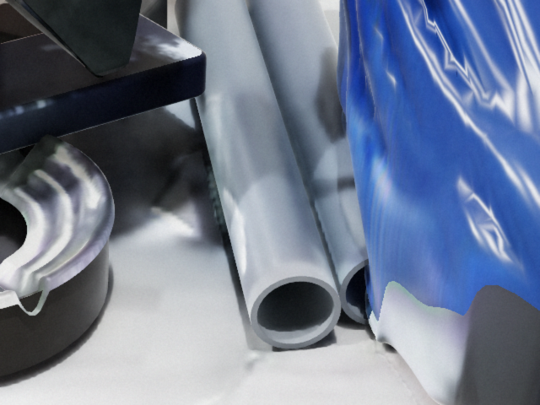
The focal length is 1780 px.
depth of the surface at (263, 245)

About 46.7 centimeters

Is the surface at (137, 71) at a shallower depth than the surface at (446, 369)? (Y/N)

N

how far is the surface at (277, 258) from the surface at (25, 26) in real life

About 14.3 centimeters

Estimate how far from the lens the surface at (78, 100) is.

About 49.5 centimeters

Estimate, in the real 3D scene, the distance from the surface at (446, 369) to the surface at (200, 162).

About 13.7 centimeters

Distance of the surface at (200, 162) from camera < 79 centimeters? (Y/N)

Y

